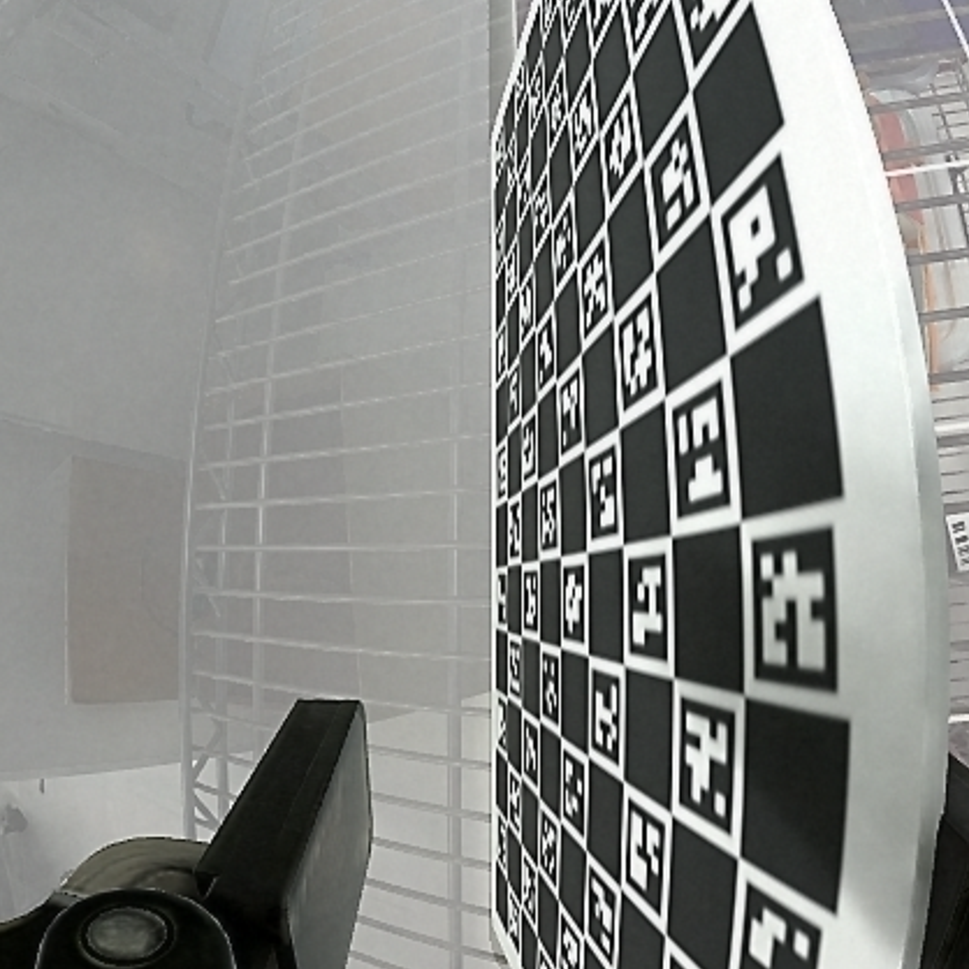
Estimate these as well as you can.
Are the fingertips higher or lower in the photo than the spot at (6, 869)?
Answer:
higher
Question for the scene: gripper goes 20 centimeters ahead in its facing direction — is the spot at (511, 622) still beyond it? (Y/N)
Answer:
N
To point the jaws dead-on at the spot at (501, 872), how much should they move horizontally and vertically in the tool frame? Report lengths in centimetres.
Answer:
left by 0.7 centimeters, then down by 11.0 centimeters
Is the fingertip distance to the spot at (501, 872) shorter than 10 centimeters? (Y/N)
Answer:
N
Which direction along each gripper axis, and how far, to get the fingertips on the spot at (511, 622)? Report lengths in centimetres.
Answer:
left by 0.4 centimeters, then down by 2.5 centimeters, then forward by 12.5 centimeters
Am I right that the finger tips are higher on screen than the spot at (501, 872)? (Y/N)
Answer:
Y
